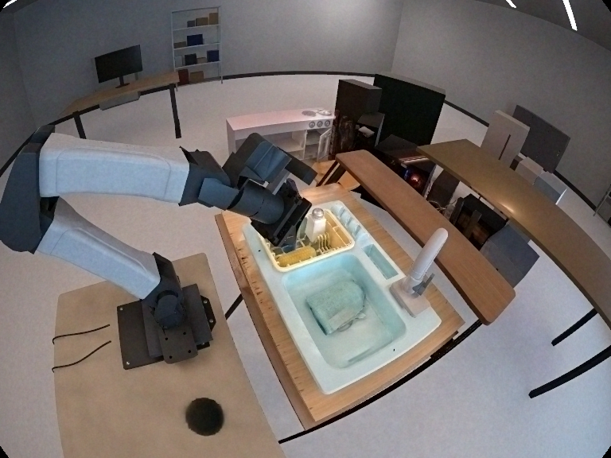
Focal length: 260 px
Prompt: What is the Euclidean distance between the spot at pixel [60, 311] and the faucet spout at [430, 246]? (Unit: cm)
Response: Roughly 83.2 cm.

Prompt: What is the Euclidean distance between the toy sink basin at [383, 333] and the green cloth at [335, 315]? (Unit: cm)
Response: Roughly 10.2 cm.

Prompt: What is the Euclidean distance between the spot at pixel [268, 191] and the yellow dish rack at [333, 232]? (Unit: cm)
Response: Roughly 20.6 cm.

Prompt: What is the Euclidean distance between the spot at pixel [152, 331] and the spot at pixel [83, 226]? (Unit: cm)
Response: Roughly 29.2 cm.

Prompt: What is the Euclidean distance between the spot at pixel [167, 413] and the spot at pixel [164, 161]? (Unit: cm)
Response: Roughly 44.0 cm.

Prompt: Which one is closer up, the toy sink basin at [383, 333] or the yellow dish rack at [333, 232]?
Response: The toy sink basin.

